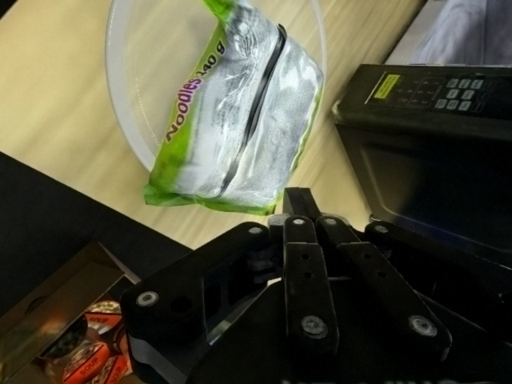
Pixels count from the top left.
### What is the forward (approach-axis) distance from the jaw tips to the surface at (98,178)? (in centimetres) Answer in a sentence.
Along the gripper's pointing direction, the surface at (98,178) lies ahead of the fingertips by 7.5 cm.

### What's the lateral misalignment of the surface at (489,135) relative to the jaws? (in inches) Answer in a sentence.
The TCP must translate sideways to align with the surface at (489,135), by 7.9 in right.

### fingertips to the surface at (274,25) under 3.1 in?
Nope.

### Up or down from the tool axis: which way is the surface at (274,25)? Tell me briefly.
Go up.

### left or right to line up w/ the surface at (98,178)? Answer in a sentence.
To center on the surface at (98,178), the arm must translate left.

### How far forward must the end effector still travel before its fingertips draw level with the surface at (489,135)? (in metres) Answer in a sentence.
The approach-axis offset between the TCP and the surface at (489,135) is 0.125 m.

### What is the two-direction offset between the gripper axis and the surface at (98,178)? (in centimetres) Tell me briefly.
You'd move 14.2 cm left and 1.2 cm down.

